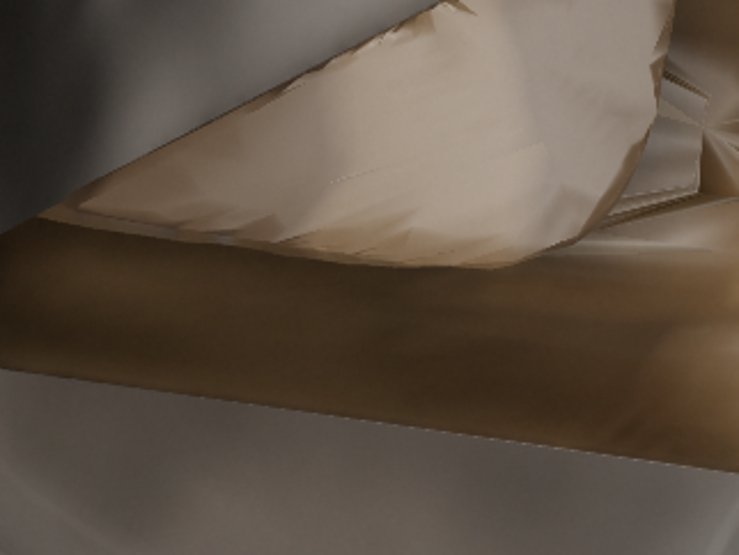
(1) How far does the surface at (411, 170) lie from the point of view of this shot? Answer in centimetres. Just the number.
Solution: 37.4
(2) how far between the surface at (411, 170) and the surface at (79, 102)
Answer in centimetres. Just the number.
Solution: 3.5
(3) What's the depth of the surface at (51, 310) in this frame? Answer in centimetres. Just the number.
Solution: 38.8
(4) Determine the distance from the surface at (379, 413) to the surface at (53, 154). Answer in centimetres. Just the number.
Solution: 5.0
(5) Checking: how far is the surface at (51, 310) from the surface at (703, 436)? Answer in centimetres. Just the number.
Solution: 7.2
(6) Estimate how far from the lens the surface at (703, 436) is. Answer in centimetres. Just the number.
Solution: 39.3
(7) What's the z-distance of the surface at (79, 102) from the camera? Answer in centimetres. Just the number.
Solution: 36.7
